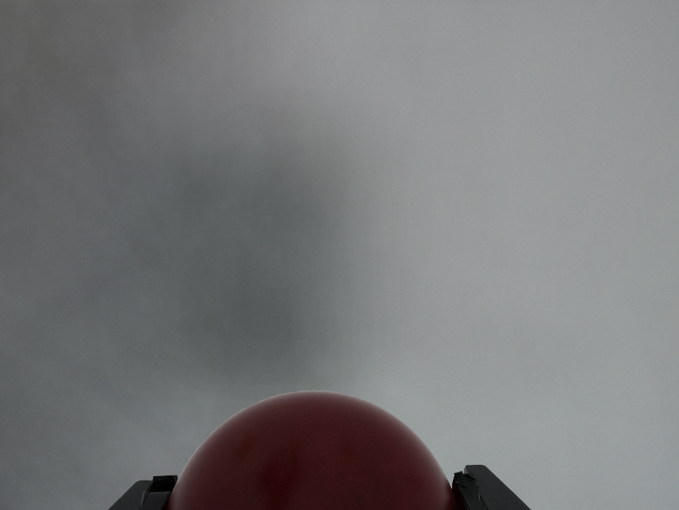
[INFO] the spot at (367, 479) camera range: 3 in
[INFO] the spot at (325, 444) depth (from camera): 3 in
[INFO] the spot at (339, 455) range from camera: 3 in
